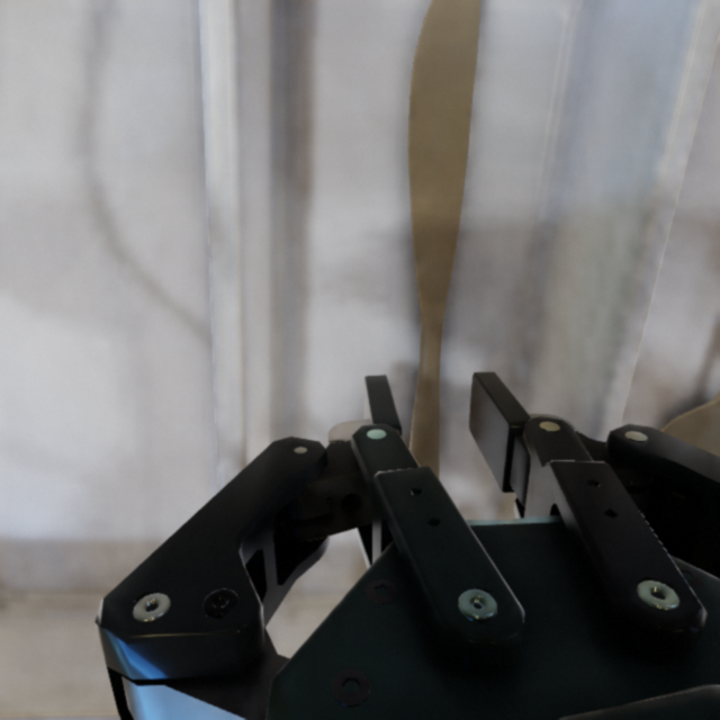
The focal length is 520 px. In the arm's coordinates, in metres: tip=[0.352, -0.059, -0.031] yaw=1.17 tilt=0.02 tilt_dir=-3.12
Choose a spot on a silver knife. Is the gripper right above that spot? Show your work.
Silver knife: at (435, 231)
Spot straight below the gripper: (414, 369)
Offset right in the image ≈ 0.005 m
Offset up in the image ≈ 0.052 m
Image right, in the arm's axes = (cos(yaw), sin(yaw)) = (cos(1.17), sin(1.17)) = (0.390, 0.921)
Image up, in the arm's axes = (-sin(yaw), cos(yaw)) = (-0.921, 0.390)
Move = offset right · image right + offset up · image up = 0.005 · (0.390, 0.921) + 0.052 · (-0.921, 0.390) = (-0.046, 0.025) m
New position = tip + move = (0.352, -0.059) + (-0.046, 0.025) = (0.306, -0.034) m
Length of the move = √((-0.046)² + 0.025²) = 0.052 m
Lined up (within 0.02 m)? 0.052 ≥ 0.02, so no
